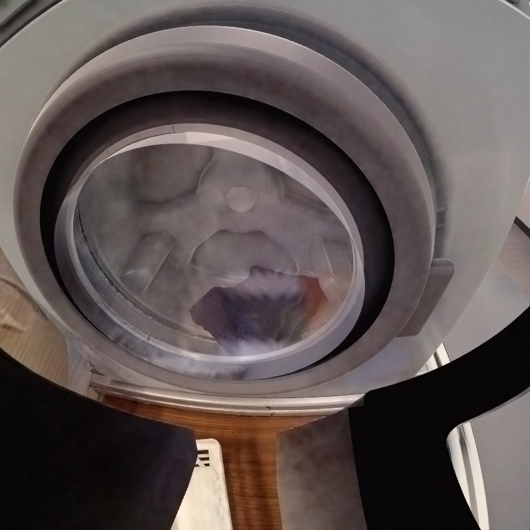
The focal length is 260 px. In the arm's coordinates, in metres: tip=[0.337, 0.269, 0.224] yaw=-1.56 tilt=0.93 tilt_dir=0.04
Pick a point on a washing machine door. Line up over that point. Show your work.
Washing machine door: pixel (317, 228)
Going straight down, the gripper lands at: (267, 477)
Error right in the image: about 0.034 m
Error up in the image: about 0.083 m
Image right, in the arm's axes = (cos(yaw), sin(yaw)) = (cos(-1.56), sin(-1.56)) = (0.011, -1.000)
Image up, in the arm's axes = (-sin(yaw), cos(yaw)) = (1.000, 0.011)
Move = error right * image right + error up * image up = 0.034 * (0.011, -1.000) + 0.083 * (1.000, 0.011) = (0.083, -0.033) m
Goal = tip + move = (0.337, 0.269) + (0.083, -0.033) = (0.420, 0.236) m
Distance to move = sqrt(0.083^2 + (-0.033)^2) = 0.089 m
Already lined up (within 0.02 m)? 0.089 >= 0.02, so no
